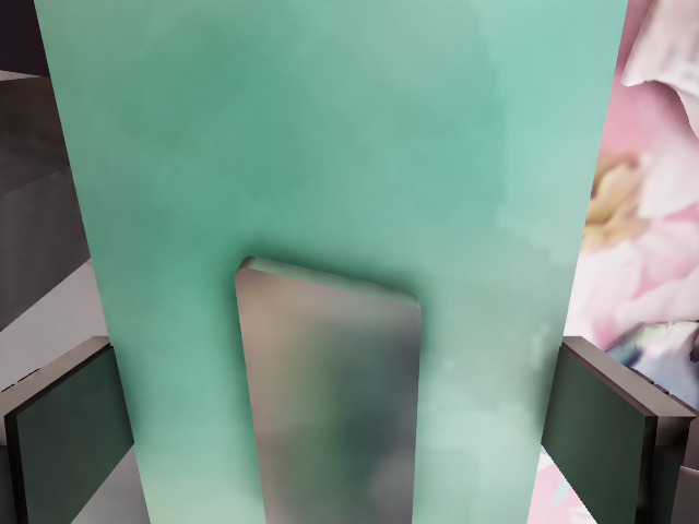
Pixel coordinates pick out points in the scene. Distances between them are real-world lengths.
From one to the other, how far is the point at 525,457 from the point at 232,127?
0.084m

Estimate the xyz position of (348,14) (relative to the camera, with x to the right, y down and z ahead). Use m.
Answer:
(0.000, -0.034, 0.069)

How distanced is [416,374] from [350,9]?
58 mm

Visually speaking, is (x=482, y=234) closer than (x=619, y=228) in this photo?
Yes

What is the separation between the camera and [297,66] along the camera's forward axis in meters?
0.071

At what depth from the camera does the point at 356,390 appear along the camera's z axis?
8.8cm

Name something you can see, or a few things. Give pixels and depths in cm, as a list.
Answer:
- small rectangular block (362, 454): 9.4 cm

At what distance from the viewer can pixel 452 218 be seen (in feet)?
0.264

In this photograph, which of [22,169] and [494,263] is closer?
[494,263]

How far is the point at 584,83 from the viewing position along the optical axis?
72 mm

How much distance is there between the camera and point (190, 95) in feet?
0.240

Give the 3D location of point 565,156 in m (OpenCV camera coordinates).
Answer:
(0.033, -0.016, 0.077)

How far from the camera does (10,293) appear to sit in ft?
1.334

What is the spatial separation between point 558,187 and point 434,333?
32 mm

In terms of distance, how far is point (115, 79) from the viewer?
0.072m

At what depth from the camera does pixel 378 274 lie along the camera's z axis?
8.5 cm

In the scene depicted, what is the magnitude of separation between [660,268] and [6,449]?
20.8 centimetres

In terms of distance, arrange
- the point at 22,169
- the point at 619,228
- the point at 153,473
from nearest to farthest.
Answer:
the point at 153,473 < the point at 619,228 < the point at 22,169
